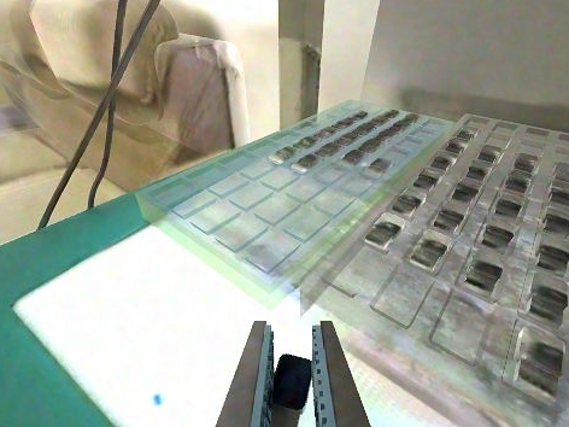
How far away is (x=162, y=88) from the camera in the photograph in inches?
29.63

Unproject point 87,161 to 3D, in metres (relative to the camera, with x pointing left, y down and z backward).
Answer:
(0.704, -0.188, -1.124)

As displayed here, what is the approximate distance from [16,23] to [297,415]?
54.25 inches

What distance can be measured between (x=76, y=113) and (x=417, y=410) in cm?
124.5

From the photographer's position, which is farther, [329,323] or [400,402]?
[400,402]

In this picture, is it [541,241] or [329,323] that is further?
[541,241]

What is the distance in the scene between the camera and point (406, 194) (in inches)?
8.26

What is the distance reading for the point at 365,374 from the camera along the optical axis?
0.151 metres

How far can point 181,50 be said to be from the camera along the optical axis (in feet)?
2.186

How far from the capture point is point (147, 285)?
0.200 m

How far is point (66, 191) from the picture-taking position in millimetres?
1035

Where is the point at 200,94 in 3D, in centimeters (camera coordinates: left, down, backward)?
(18.7, -26.6, -69.8)

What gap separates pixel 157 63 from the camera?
28.28 inches

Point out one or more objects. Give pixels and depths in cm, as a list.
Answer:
- clear tray (238, 212): 22.3 cm

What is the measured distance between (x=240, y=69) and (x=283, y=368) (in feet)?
2.474

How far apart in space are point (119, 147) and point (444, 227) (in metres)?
0.881

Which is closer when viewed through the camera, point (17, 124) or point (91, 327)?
point (91, 327)

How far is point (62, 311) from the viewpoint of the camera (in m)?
0.185
